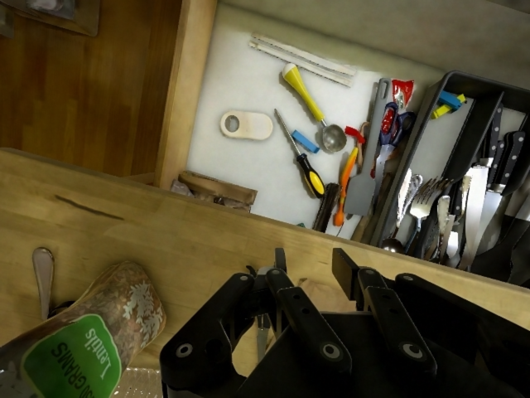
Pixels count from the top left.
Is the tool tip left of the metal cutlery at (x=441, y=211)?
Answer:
yes
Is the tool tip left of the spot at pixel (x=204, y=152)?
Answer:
no
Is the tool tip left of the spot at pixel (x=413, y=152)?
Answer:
yes
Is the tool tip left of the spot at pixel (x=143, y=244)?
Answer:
no
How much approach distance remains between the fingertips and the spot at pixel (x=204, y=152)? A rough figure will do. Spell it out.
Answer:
twenty-six centimetres
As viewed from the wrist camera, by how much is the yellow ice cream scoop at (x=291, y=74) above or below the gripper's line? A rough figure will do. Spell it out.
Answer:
up twenty-four centimetres
